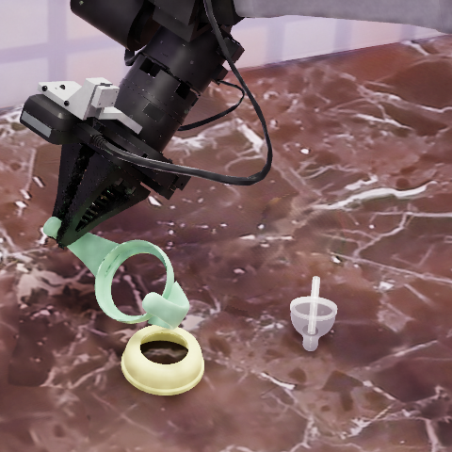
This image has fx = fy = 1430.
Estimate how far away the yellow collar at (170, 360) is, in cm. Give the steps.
Real size: about 6.3 cm
Endpoints: (121, 360), (203, 360)
Size in the image = 203 - 121 = 82 px
Distance = focal length * real size / size in the image = 1430 * 6.3 / 82 = 109.9 cm
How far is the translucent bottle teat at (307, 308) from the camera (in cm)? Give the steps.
Real size: about 3.6 cm
Endpoints: (295, 298), (330, 329)
Size in the image = sqrt((330 - 295)^2 + (329 - 298)^2) = 47 px
Distance = focal length * real size / size in the image = 1430 * 3.6 / 47 = 109.5 cm
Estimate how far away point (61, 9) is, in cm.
134.3
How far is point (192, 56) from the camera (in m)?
1.081
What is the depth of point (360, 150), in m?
1.355
